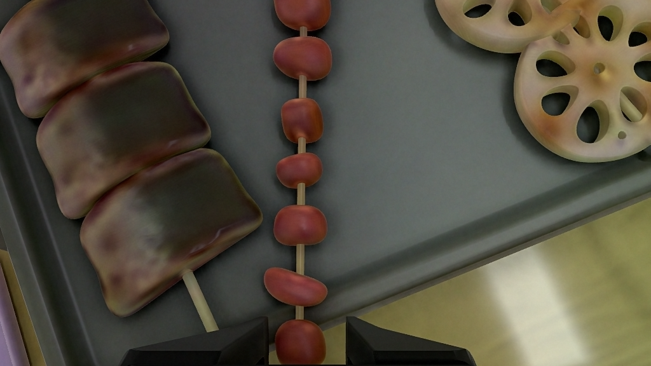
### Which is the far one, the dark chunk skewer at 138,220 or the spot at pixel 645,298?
The spot at pixel 645,298

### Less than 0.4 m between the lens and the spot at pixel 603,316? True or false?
True

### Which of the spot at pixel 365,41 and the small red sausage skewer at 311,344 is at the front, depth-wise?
The small red sausage skewer at 311,344

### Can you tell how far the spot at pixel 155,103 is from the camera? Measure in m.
0.226 m

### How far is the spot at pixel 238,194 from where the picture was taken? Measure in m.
0.220 m

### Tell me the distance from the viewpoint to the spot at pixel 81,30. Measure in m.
0.230 m

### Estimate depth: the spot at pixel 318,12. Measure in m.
0.228 m

